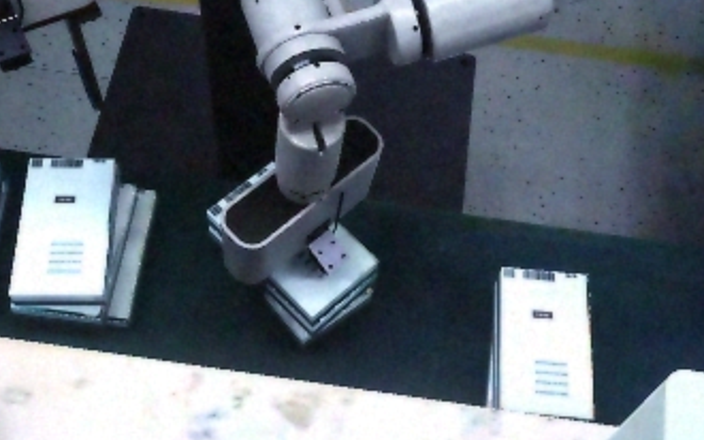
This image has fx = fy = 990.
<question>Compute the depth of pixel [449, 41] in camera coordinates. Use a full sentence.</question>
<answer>From the look of it, pixel [449, 41] is 28.4 in from the camera.</answer>
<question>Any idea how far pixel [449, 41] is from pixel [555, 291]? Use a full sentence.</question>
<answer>The 3D distance between pixel [449, 41] and pixel [555, 291] comes to 13.6 in.</answer>
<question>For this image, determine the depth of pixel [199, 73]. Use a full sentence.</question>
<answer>Pixel [199, 73] sits 61.9 in from the camera.</answer>
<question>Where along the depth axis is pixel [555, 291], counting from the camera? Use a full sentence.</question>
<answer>Pixel [555, 291] is at a depth of 38.2 in.</answer>
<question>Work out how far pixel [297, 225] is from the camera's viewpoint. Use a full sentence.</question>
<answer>The camera sees pixel [297, 225] at a depth of 33.0 in.</answer>
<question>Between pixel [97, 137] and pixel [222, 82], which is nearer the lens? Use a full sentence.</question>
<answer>Out of pixel [222, 82] and pixel [97, 137], closest to the camera is pixel [222, 82].</answer>
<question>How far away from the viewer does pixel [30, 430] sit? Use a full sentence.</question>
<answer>Pixel [30, 430] has a depth from the camera of 21.1 in.</answer>
